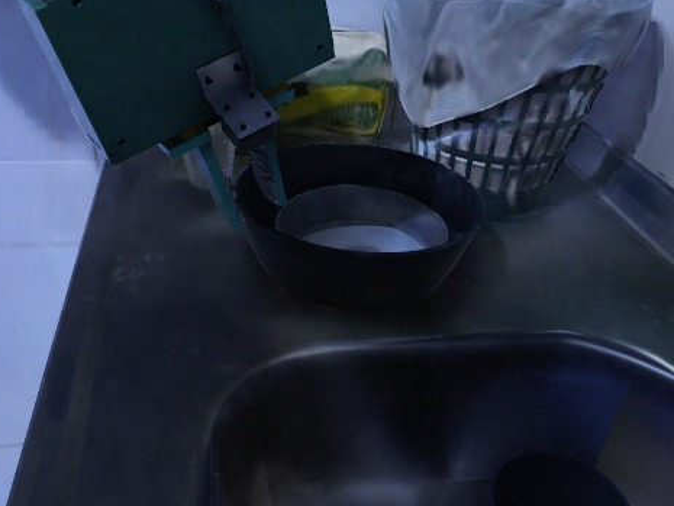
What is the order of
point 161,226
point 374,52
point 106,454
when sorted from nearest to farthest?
point 106,454, point 161,226, point 374,52

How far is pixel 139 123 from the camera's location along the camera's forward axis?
1.155ft

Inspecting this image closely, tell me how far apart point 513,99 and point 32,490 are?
451 millimetres

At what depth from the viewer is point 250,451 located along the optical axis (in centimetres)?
42.7

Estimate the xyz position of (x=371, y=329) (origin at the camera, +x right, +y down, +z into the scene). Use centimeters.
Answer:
(2.5, 5.5, 46.6)

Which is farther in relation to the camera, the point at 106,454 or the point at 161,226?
the point at 161,226

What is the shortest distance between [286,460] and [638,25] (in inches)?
17.39

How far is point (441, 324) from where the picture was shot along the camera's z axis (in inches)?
18.80

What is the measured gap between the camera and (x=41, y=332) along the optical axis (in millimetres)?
877

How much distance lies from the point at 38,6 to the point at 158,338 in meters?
0.223

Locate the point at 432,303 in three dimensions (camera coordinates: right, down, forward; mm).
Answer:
(73, 39, 498)

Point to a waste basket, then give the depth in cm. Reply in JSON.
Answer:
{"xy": [494, 115], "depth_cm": 56.3}

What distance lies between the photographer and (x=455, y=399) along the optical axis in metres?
0.481

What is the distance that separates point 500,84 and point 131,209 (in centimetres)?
33.8

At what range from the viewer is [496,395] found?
0.486m

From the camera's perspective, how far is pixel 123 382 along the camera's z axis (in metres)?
0.406

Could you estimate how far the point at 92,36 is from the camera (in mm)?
317

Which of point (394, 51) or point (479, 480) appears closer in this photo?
point (479, 480)
